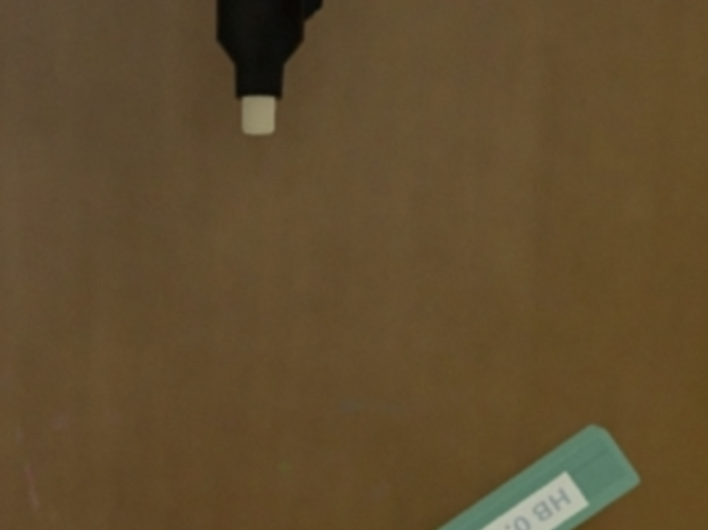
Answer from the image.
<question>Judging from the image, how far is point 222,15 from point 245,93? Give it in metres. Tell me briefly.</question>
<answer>Somewhere around 0.010 m.</answer>
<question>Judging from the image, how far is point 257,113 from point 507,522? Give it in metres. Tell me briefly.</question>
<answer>Somewhere around 0.081 m.</answer>
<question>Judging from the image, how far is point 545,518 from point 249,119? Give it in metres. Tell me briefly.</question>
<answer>Somewhere around 0.084 m.</answer>
